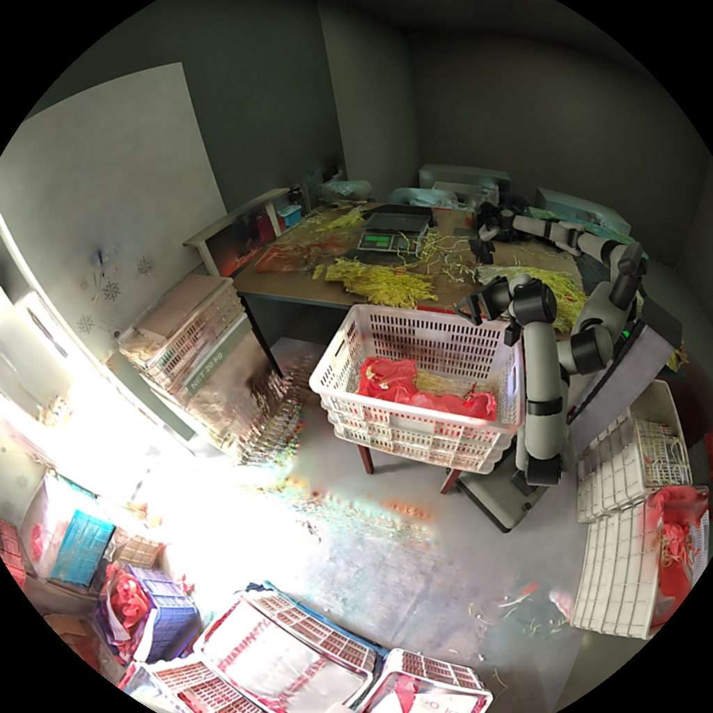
Query: What is the distance between the camera and the crate at (597, 537)?
Result: about 86.5 centimetres
Query: Could you estimate how far the white plastic basket at (499, 380) is from the camera?
Result: about 102.5 centimetres
Query: I'd like to know the distance between the crate at (597, 537) and the big carton at (241, 376).
Result: about 213.9 centimetres
Query: From the camera, how far is the spot at pixel (355, 159)?
Result: about 224.9 centimetres
Query: From the camera's point of view, how much farther is the big carton at (241, 376) than the spot at pixel (629, 459)?
Result: about 66.6 centimetres
Query: Tell me the distance from the viewpoint to the spot at pixel (362, 189).
Result: about 182.1 centimetres
Query: Checking: how far is the spot at pixel (451, 423) from my camera right now?
Result: about 68.4 centimetres
Query: Depth to the spot at pixel (324, 150), please.
Result: about 188.6 centimetres
